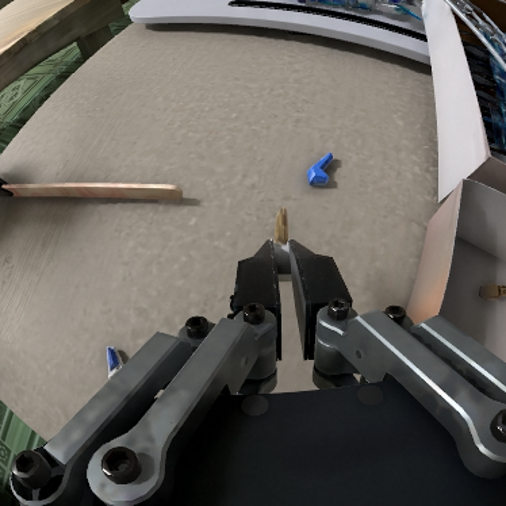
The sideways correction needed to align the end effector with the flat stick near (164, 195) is 3 inches to the left.
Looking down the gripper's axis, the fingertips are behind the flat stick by 3 inches.
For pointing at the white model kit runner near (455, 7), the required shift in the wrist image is up.
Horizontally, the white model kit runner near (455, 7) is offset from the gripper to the right.
